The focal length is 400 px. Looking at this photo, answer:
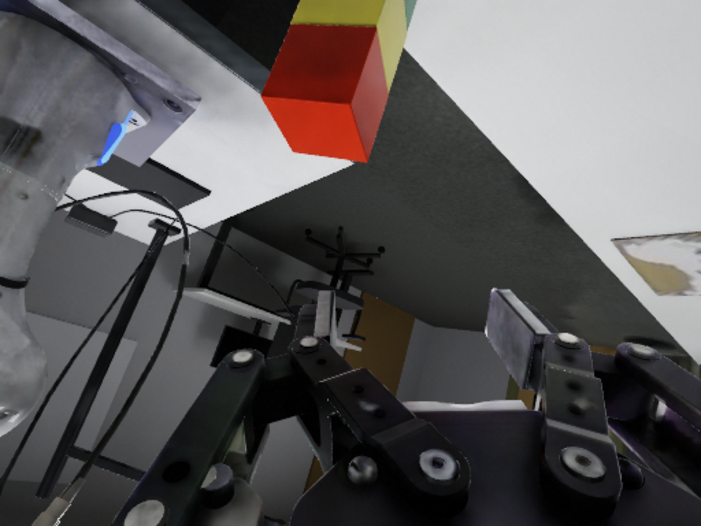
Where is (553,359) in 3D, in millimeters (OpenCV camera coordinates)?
(56, 26, 111)

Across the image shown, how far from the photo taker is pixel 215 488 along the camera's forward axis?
0.075m

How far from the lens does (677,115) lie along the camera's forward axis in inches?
12.73

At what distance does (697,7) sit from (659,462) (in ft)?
0.932

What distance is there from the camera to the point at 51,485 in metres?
0.916

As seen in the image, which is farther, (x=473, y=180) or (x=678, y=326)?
(x=473, y=180)

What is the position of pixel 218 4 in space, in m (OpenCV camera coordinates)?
(-0.387, -0.755, 1.178)

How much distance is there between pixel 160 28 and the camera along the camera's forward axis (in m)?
0.378

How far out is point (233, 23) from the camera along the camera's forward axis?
1366mm

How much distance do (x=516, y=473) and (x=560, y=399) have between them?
0.071 ft

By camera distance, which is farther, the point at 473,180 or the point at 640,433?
the point at 473,180

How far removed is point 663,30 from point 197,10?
131.8 cm

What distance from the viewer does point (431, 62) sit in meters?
0.344

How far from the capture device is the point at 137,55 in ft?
1.396

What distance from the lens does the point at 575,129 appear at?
0.368 meters

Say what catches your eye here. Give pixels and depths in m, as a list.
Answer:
- red cube [337,66]: 0.201 m
- cardboard sheet [678,276]: 0.567 m

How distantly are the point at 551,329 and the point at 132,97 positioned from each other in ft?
1.686

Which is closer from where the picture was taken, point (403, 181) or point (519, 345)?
point (519, 345)
